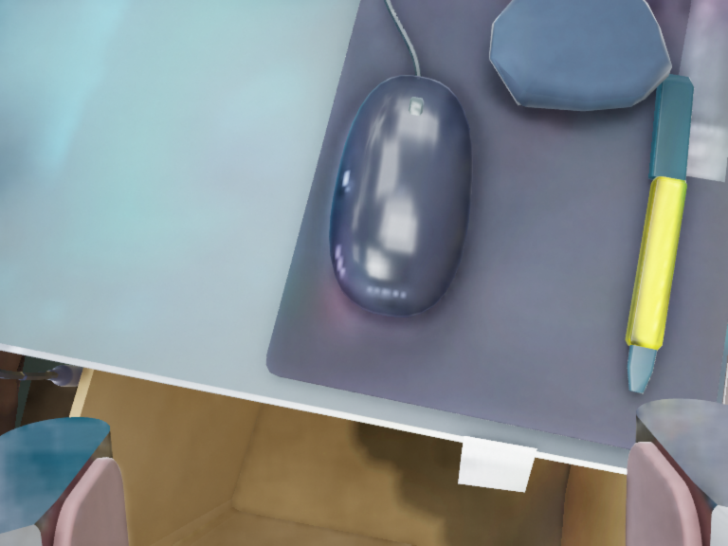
Can you tell how far the dark computer mouse at (408, 243) is from the camera?
Answer: about 12.0 inches
Can you tell how far the spot at pixel (369, 180) is from the camera?
Answer: about 12.3 inches
Can you tell how far the spot at pixel (317, 373) is from the camera?
Answer: about 13.0 inches
Can you tell how far the spot at pixel (347, 525) is from the camera?
Answer: about 39.7 inches
